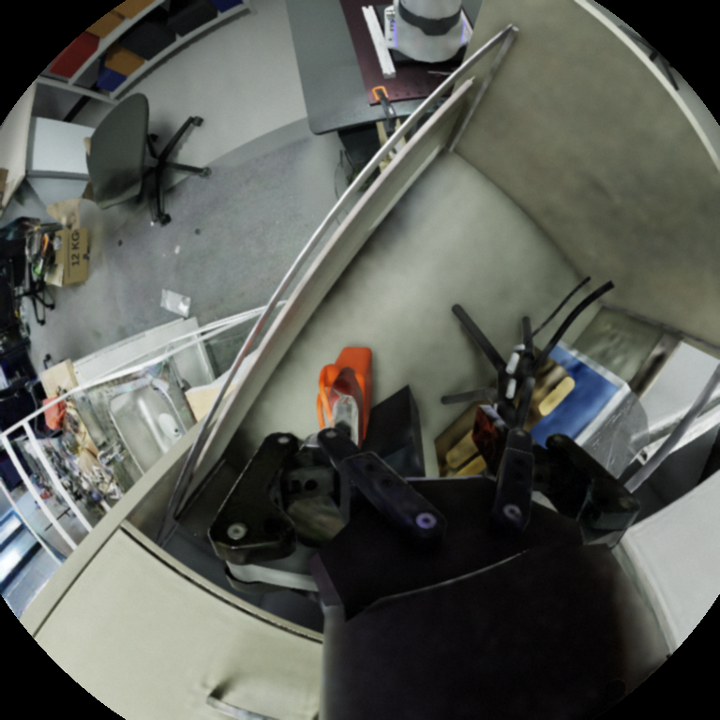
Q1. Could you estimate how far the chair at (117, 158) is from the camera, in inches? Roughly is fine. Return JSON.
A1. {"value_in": 32}

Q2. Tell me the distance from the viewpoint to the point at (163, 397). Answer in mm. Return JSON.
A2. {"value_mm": 659}

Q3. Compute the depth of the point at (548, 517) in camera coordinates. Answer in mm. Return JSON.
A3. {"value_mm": 70}

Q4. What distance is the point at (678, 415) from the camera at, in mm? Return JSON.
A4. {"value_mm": 197}

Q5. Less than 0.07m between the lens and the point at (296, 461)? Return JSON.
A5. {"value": false}

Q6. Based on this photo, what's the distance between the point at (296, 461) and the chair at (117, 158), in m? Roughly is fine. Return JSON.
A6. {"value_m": 1.64}

